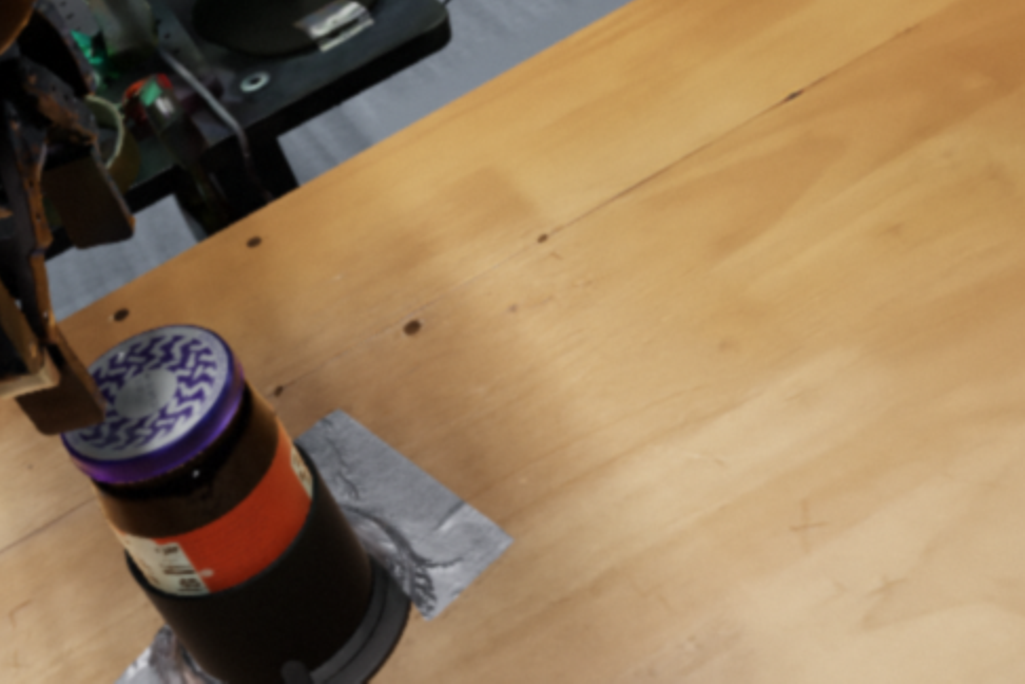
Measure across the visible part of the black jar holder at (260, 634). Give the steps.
True size ≈ 7.7 cm
Edge pixels: (189, 655), (356, 536)
Size in the image = √((356 - 189)² + (655 - 536)²) = 205 px
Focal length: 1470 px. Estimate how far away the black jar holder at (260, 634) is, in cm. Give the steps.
Distance = focal length × true size / size in the image = 1470 × 7.7 / 205 = 55.2 cm
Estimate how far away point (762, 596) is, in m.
0.529
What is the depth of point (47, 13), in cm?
47.8
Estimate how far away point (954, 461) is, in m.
0.543
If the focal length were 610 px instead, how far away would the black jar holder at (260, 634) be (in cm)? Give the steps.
Distance = focal length × true size / size in the image = 610 × 7.7 / 205 = 22.9 cm
